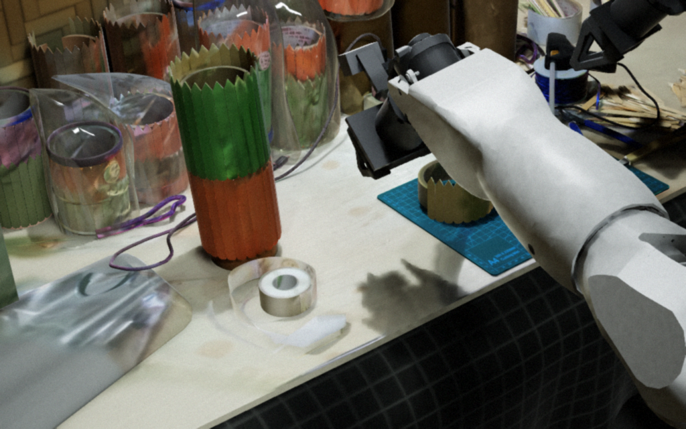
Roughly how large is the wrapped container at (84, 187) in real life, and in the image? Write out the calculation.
True size ≈ 18.6 cm
Edges: (74, 91), (104, 237)
Apparent size = √((104 − 74)² + (237 − 91)²) = 149 px
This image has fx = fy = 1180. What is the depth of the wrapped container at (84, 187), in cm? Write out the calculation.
Distance from the camera = focal length × true size ÷ apparent size = 1180 × 18.6 ÷ 149 = 147.3 cm
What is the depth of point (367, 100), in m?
1.683
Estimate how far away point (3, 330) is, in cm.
130.8
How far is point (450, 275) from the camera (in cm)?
138.6
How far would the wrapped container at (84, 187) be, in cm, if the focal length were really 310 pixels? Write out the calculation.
Distance from the camera = focal length × true size ÷ apparent size = 310 × 18.6 ÷ 149 = 38.7 cm
